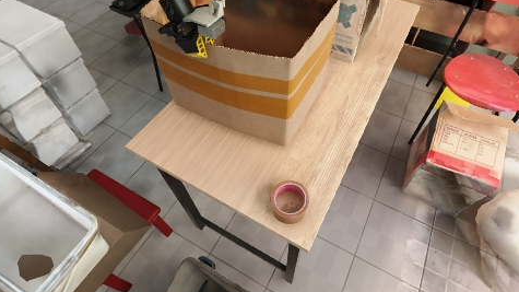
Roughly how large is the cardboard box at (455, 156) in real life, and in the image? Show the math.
Actual span ≈ 42.7 cm
Endpoints: (416, 141), (501, 175)
Span in pixels = √((501 − 416)² + (175 − 141)²) = 92 px
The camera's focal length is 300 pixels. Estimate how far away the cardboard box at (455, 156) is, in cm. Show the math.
Distance = focal length × actual span / span in pixels = 300 × 42.7 / 92 = 139.2 cm
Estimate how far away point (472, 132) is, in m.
1.297
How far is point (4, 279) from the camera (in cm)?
91.9
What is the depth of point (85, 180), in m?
1.226
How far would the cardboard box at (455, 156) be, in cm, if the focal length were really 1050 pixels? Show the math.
Distance = focal length × actual span / span in pixels = 1050 × 42.7 / 92 = 487.3 cm
